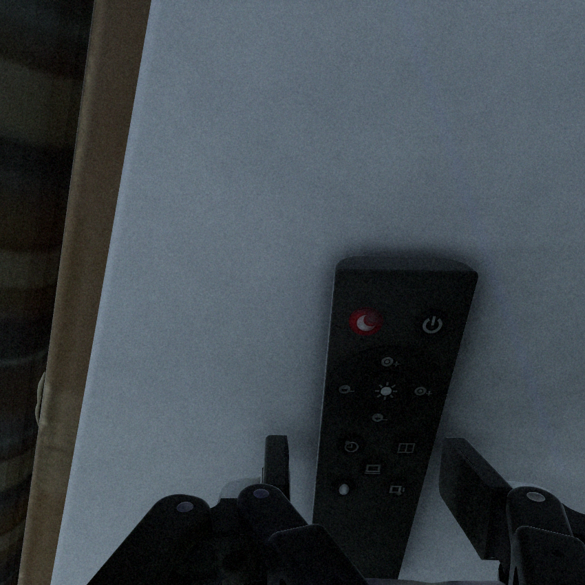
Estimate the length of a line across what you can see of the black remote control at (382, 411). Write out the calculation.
Actual span ≈ 3.9 cm
Edge pixels: (322, 395), (438, 426)
Span in the image = √((438 − 322)² + (426 − 395)²) = 120 px
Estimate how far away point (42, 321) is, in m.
0.235
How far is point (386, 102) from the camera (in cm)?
11.7
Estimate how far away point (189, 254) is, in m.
0.139
